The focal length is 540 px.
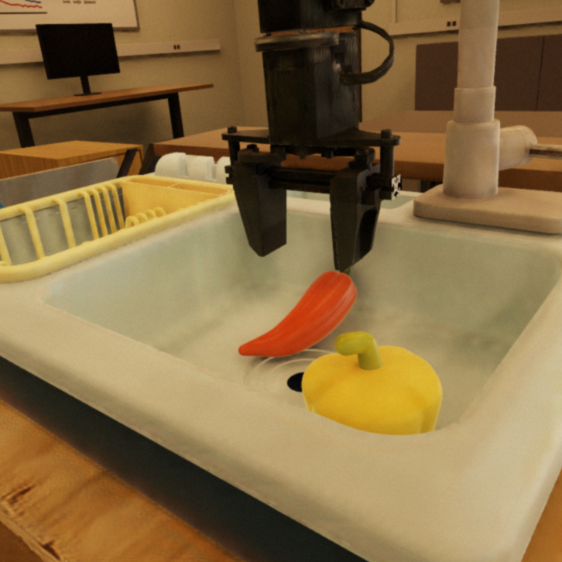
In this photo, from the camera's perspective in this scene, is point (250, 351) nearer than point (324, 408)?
No

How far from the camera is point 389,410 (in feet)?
0.565

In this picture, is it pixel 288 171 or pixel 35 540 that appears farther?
pixel 288 171

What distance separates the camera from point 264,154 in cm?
27.1

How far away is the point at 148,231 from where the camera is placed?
0.319 meters

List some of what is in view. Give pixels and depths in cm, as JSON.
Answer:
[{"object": "red chili pepper", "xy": [299, 331], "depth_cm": 28.6}, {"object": "faucet", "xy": [497, 207], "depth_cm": 28.9}, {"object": "yellow dish rack", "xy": [165, 200], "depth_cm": 41.0}]

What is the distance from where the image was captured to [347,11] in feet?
0.819

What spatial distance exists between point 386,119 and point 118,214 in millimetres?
1409

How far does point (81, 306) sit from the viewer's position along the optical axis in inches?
10.95

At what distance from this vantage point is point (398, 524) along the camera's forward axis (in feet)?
0.384

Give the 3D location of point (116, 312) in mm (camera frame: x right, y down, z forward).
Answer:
(-90, 17, 295)

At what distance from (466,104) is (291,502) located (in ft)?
0.792

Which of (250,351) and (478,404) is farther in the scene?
(250,351)

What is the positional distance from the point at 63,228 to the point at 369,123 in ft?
4.495

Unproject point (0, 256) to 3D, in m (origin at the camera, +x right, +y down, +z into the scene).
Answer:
(-0.195, -0.017, 0.374)

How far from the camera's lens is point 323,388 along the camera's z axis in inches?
7.47

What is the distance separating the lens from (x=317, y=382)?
0.193 meters

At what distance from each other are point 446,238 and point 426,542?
0.666 ft
